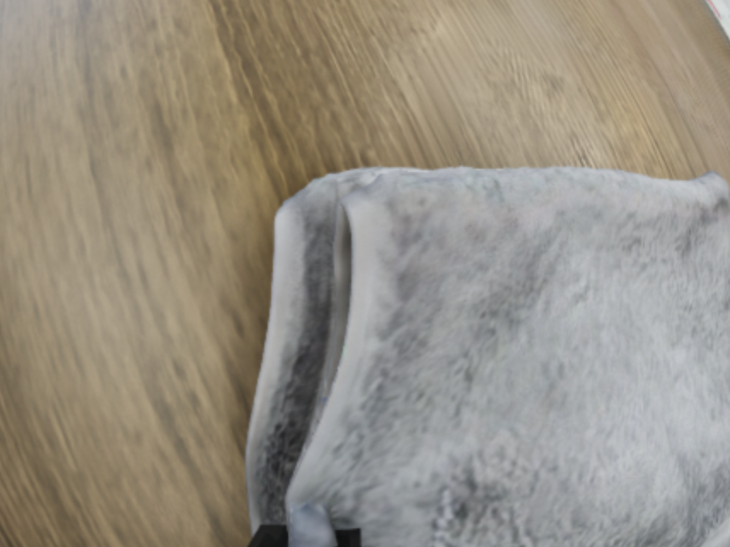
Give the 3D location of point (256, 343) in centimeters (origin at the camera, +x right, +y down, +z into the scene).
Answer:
(-2.4, 1.6, 9.6)

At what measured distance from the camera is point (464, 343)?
0.087m

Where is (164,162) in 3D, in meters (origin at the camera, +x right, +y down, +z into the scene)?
(-0.048, -0.027, 0.097)

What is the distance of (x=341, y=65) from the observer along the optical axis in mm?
114

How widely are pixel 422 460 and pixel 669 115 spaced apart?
182mm

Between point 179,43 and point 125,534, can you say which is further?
point 179,43

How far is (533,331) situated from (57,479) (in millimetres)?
117

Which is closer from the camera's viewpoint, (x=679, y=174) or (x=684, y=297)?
(x=684, y=297)

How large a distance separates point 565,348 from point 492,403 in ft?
0.076

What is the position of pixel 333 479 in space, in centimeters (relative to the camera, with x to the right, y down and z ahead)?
(-0.6, 4.1, 8.1)

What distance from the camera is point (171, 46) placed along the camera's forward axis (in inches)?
3.99

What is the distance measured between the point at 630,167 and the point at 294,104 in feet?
0.399

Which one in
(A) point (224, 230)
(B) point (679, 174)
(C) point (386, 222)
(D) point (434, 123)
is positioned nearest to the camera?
(C) point (386, 222)

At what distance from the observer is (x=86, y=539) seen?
76 mm

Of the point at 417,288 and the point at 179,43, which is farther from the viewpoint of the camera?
the point at 179,43

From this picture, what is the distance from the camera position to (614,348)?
10.2cm

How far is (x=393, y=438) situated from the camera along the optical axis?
8.5 centimetres

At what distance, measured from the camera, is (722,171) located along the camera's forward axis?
0.165 metres

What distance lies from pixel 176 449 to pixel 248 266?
45 millimetres

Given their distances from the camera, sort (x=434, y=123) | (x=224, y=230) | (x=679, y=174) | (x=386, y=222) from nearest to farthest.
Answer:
(x=386, y=222)
(x=224, y=230)
(x=434, y=123)
(x=679, y=174)

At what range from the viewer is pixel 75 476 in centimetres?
7.9

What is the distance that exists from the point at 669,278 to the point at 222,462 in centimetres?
13.6

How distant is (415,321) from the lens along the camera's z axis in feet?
0.264
